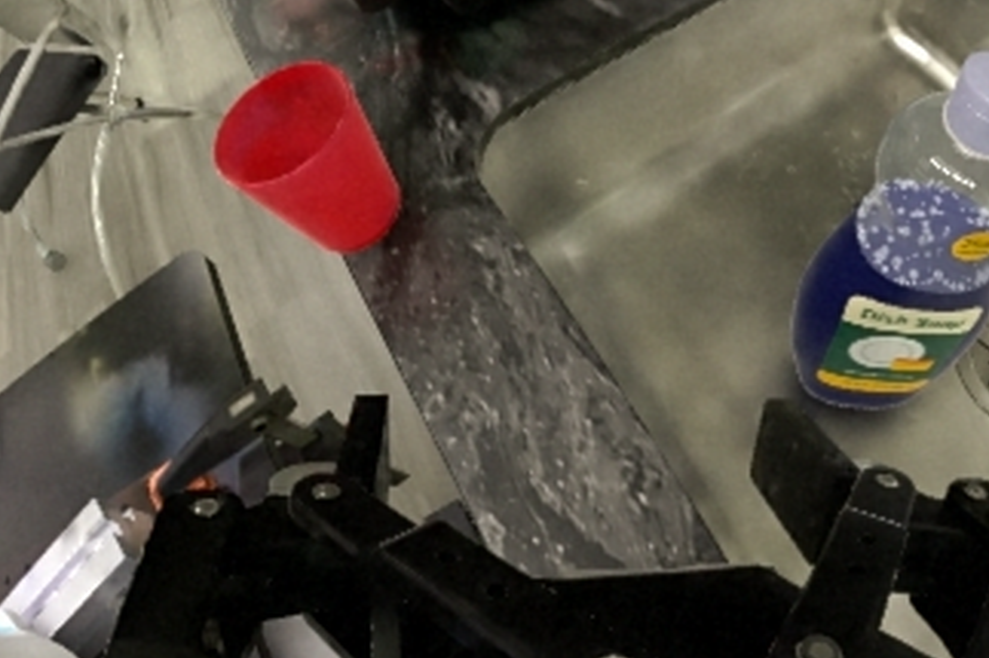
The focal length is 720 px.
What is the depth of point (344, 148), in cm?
32.4
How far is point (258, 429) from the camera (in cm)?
39.5
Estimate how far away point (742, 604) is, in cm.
8.8
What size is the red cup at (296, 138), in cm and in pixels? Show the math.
Physical span ≈ 10.5 cm
Endpoints: (248, 90), (386, 229)
Apparent span = √((386 - 248)² + (229 - 90)²) = 196 px
